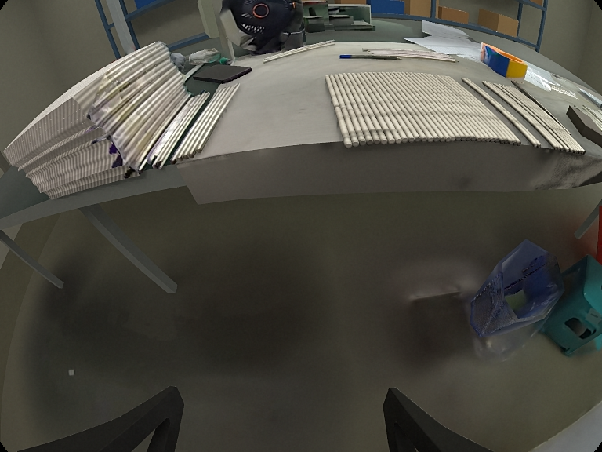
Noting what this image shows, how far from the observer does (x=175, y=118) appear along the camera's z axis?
36.3 centimetres

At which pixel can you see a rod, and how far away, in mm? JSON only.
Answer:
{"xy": [428, 137], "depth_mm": 249}

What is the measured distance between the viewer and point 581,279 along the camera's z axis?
49.2 centimetres

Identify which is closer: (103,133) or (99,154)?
(103,133)

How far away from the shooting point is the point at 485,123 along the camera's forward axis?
0.265 meters

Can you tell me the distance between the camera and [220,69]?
51.1 centimetres

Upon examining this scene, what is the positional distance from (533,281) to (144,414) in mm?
1091

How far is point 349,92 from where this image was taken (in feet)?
1.086

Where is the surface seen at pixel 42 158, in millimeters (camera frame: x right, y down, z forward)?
(-388, -101, 232)

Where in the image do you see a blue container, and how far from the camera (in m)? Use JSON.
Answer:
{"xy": [530, 265], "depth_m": 0.637}

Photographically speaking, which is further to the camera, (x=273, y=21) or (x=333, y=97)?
(x=273, y=21)

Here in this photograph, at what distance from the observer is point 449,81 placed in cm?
35.8

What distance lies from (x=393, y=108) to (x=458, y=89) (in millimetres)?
170

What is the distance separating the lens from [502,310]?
53.4cm

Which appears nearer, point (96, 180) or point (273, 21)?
point (96, 180)

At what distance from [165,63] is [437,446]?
520 mm

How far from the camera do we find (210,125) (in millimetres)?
319

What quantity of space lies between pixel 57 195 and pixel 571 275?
4.990 feet

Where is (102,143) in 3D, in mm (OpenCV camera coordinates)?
(-239, -99, 230)
